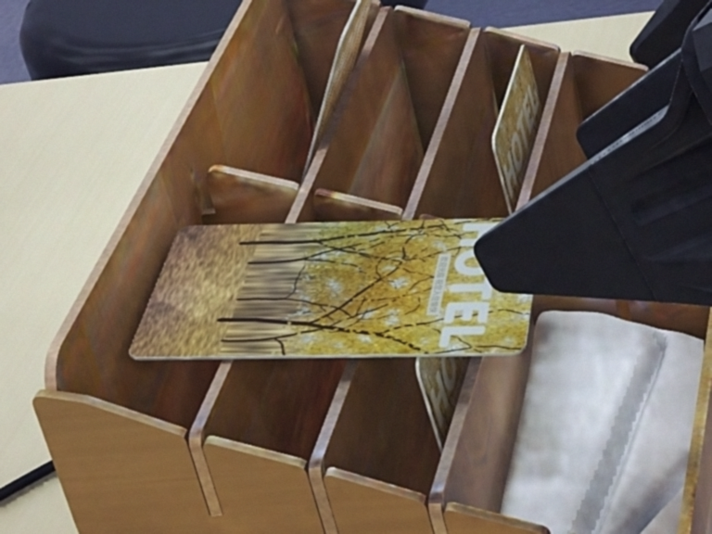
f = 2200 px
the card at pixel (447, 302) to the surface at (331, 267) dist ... 32 millimetres
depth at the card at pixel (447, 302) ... 474 millimetres
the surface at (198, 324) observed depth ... 478 millimetres
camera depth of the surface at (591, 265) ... 410 millimetres
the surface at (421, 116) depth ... 624 millimetres
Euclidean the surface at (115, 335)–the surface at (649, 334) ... 129 millimetres
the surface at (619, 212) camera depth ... 401 millimetres
